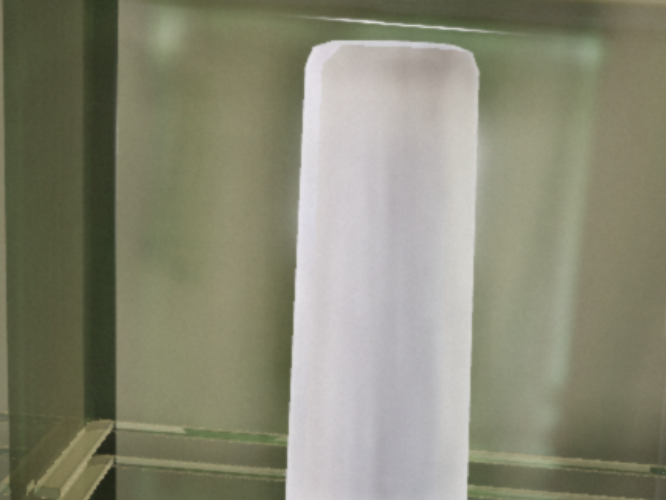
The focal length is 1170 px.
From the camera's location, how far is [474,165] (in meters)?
0.098

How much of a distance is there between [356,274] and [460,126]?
0.014 m

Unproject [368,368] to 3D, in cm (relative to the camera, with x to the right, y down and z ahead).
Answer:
(0.3, 1.0, 9.4)

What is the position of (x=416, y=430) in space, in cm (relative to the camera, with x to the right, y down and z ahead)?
(0.7, 1.5, 9.5)

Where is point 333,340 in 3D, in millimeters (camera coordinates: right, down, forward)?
(0, 7, 95)

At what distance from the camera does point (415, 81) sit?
0.092m

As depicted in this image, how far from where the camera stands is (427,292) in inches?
3.71

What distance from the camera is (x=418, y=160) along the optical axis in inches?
3.66

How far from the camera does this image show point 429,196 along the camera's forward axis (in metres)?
0.094

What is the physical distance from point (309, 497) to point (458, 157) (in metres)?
0.031

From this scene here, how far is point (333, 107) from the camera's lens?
9.4 cm

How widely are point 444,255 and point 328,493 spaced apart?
0.022 meters

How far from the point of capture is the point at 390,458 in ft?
0.311

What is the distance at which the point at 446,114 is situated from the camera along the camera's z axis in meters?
0.094

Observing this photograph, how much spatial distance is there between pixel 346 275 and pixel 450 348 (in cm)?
1.1

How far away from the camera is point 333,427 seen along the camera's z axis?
0.096 metres
